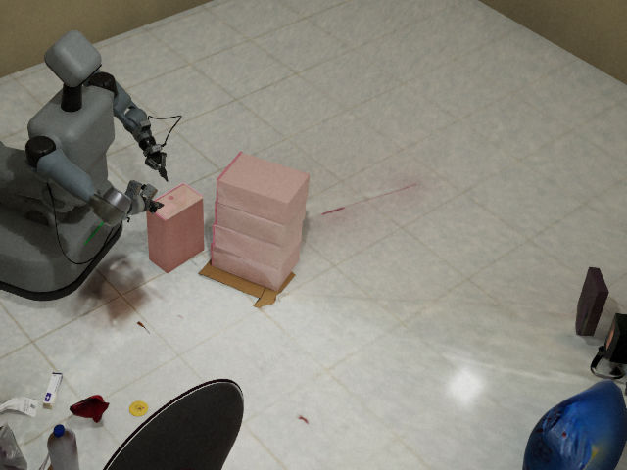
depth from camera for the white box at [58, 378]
3.63 m
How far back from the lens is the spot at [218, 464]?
2.68 m
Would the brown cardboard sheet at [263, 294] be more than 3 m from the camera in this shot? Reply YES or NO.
YES
